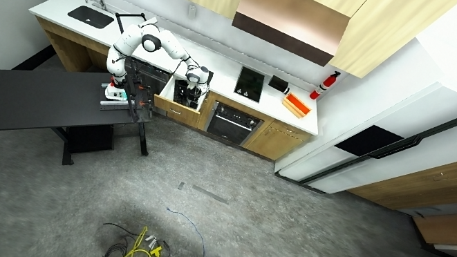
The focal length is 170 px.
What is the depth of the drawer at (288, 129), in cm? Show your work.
Actual span ≈ 45.4 cm
Edge pixels: (272, 122), (308, 138)
Span in pixels = sqrt((308 - 272)^2 + (138 - 122)^2) = 39 px
Depth = focal length * actual span / span in pixels = 170 * 45.4 / 39 = 197.9 cm
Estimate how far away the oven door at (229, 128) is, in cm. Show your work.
Actual span ≈ 59.0 cm
Edge pixels: (207, 119), (250, 137)
Span in pixels = sqrt((250 - 207)^2 + (137 - 119)^2) = 47 px
Depth = focal length * actual span / span in pixels = 170 * 59.0 / 47 = 213.4 cm
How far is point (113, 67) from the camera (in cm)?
114.6
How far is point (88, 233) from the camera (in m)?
1.61
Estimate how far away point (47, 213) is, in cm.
161.0
